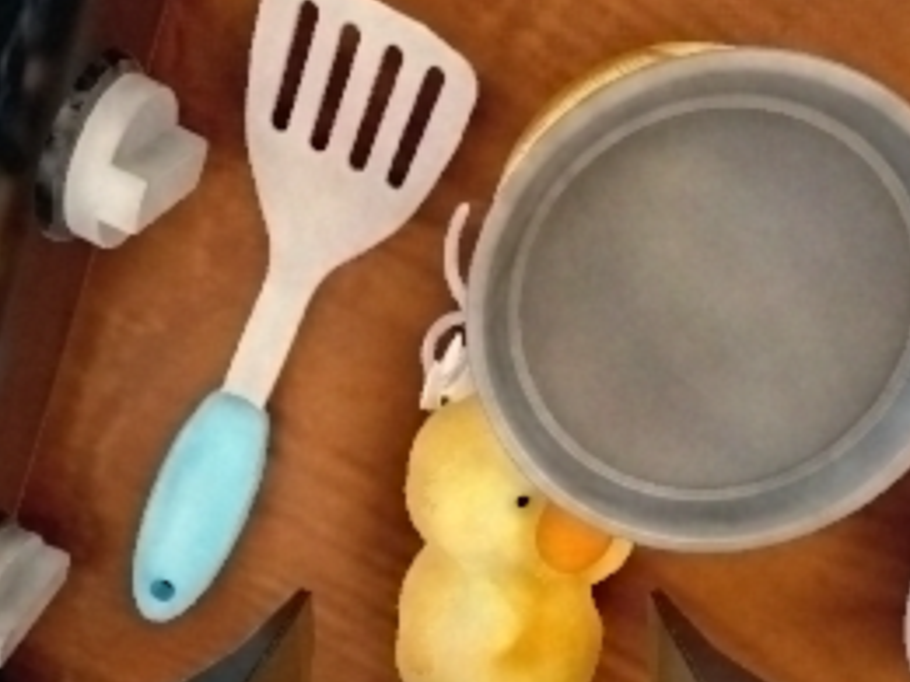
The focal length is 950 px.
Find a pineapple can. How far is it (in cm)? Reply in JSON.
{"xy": [726, 299], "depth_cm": 12.5}
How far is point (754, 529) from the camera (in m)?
0.134
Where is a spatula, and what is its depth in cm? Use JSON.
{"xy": [204, 491], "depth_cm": 18.6}
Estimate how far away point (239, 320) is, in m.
0.181
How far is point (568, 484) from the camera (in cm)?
13.3
